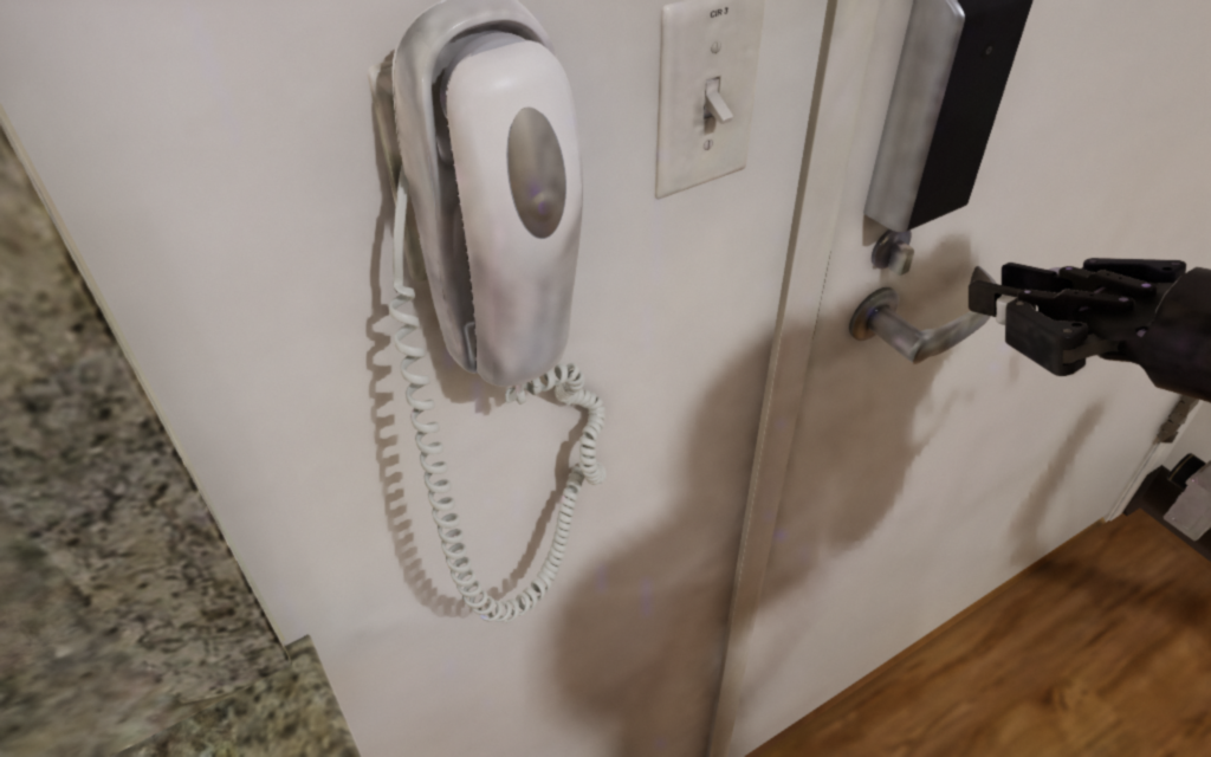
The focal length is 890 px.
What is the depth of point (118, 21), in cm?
33.2
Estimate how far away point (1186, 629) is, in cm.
154.3
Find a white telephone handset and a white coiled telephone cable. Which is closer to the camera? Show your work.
White telephone handset: pixel (492, 101), depth: about 34.4 cm
White coiled telephone cable: pixel (591, 471), depth: about 60.3 cm
Compare the depths: 34.4 < 60.3
Closer: white telephone handset
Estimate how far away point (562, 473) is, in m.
0.66
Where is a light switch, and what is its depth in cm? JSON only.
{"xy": [705, 153], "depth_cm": 52.8}
